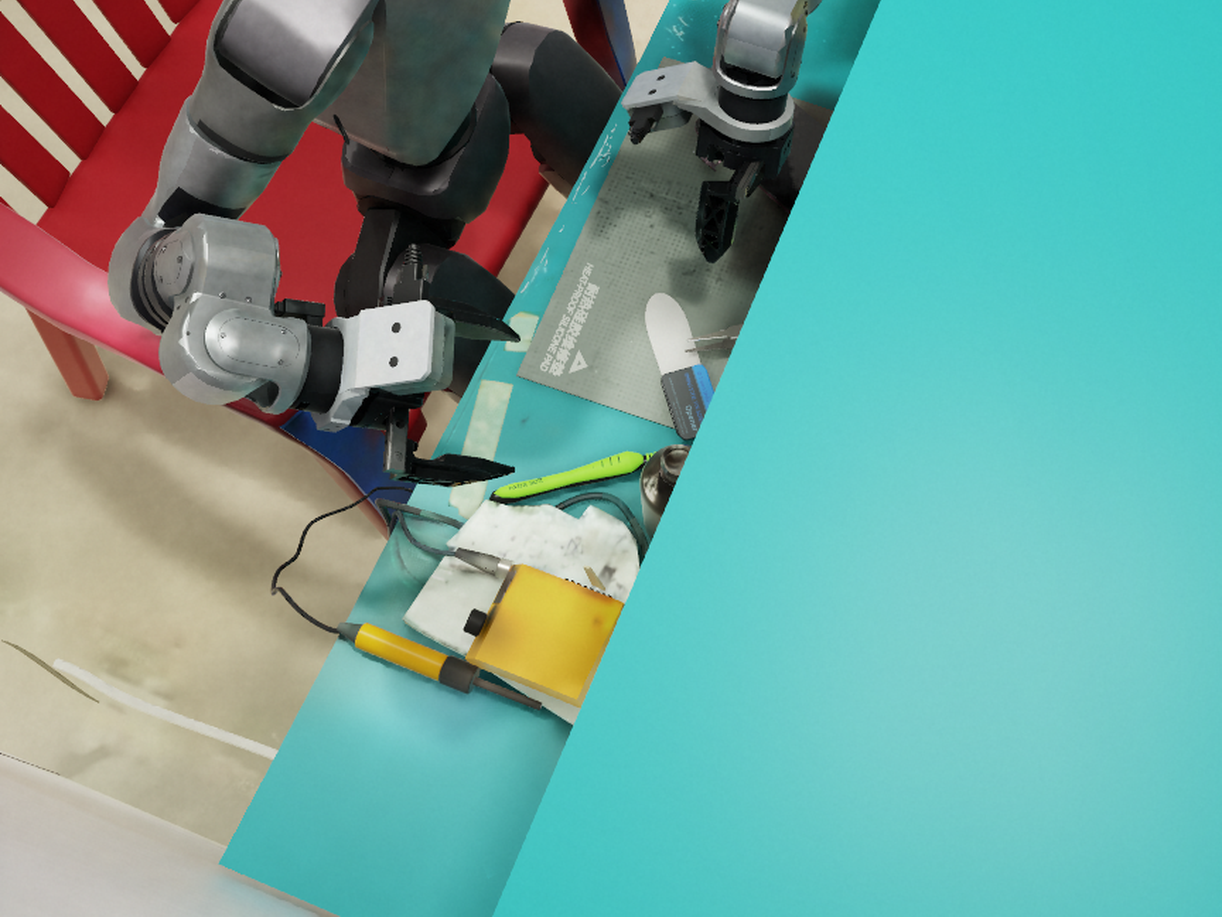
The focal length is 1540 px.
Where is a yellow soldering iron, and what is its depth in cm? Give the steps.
Pixel: (383, 640)
Edges: (338, 626), (540, 707)
Size in the image = √((540 - 338)² + (707 - 626)²) = 218 px
Physical size ≈ 16.1 cm
Depth = focal length × physical size / size in the image = 1540 × 16.1 / 218 = 113.7 cm
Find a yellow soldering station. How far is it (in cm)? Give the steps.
Pixel: (524, 617)
Edges: (500, 676), (542, 571)
Size in the image = √((542 - 500)² + (676 - 571)²) = 113 px
Physical size ≈ 8.0 cm
Depth = focal length × physical size / size in the image = 1540 × 8.0 / 113 = 109.0 cm
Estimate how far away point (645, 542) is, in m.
1.160
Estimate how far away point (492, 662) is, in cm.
107.9
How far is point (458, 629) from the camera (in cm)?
112.9
